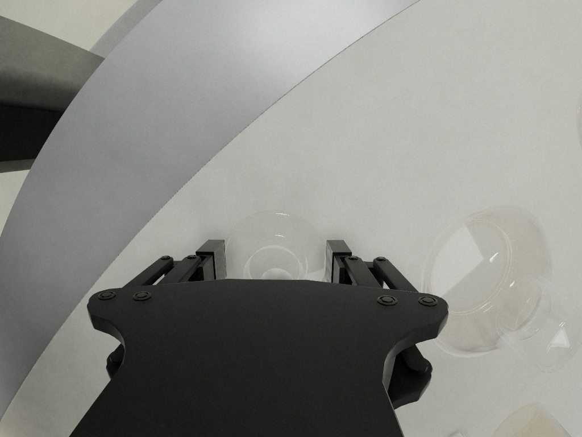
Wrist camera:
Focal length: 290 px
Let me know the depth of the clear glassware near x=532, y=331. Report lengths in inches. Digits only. 3.0
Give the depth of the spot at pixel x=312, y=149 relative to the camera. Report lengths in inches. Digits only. 5.7
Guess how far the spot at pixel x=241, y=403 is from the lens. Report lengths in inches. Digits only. 1.3
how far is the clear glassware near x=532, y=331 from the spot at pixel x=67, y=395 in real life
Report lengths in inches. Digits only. 14.5
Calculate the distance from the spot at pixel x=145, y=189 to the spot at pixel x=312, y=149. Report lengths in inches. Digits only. 3.9
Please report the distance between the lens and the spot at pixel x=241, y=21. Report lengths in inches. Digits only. 5.3
